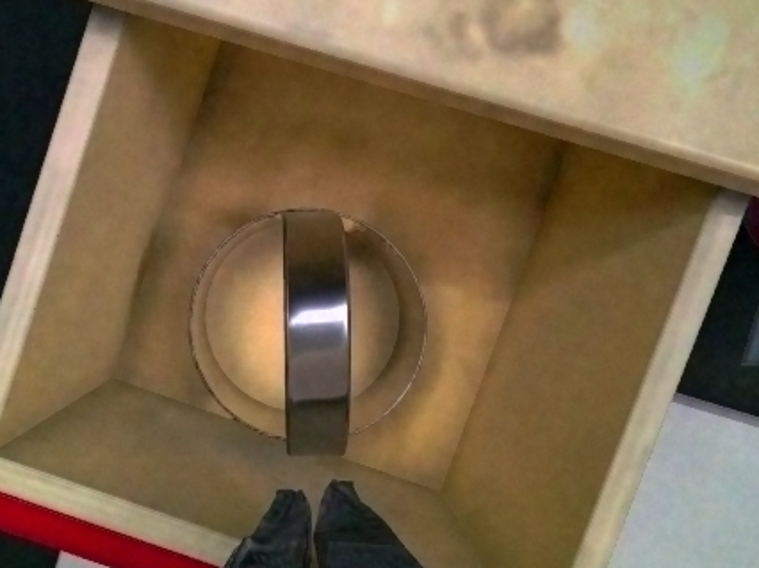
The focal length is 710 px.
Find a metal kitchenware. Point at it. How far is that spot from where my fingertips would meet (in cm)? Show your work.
Where the fingertips would meet: at (311, 496), depth: about 11.6 cm
Metal kitchenware: at (307, 324), depth: about 12.6 cm
Ahead = object depth - fingertip depth = 12.6 - 11.6 = 1.0 cm
Right of the fingertips: about 0.0 cm
Down from the fingertips: about -2.8 cm
Straight-line distance = sqrt(ahead^2 + right^2 + down^2) = sqrt(1.0^2 + 0.0^2 + (-2.8)^2) = 3.0 cm
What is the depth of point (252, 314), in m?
0.20
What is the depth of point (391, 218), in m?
0.20
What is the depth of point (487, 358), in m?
0.20
